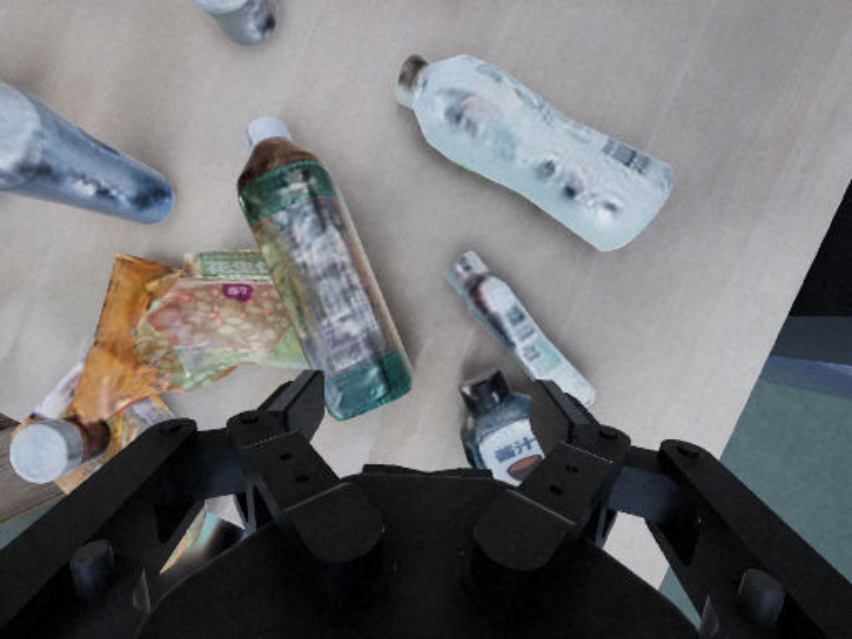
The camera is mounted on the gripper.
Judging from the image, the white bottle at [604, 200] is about 171 mm long.
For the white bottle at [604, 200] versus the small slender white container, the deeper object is the small slender white container.
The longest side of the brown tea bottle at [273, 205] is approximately 190 mm.
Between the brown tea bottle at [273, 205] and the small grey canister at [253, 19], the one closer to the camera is the brown tea bottle.
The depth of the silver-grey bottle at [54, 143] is 195 mm.
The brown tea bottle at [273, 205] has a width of 64 mm.
